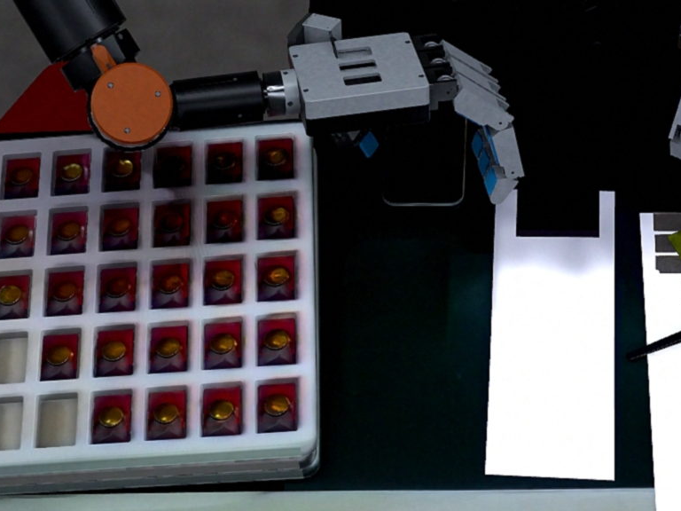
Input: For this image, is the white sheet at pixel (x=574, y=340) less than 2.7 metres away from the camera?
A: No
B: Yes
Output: B: Yes
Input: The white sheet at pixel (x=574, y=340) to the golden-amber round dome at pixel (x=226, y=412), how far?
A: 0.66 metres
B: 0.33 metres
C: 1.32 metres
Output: B: 0.33 metres
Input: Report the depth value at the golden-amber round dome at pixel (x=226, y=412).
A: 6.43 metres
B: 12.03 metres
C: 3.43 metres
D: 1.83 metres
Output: D: 1.83 metres
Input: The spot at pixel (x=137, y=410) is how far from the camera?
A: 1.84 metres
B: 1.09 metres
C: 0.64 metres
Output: A: 1.84 metres
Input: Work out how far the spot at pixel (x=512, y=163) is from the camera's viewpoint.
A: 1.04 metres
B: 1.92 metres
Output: B: 1.92 metres
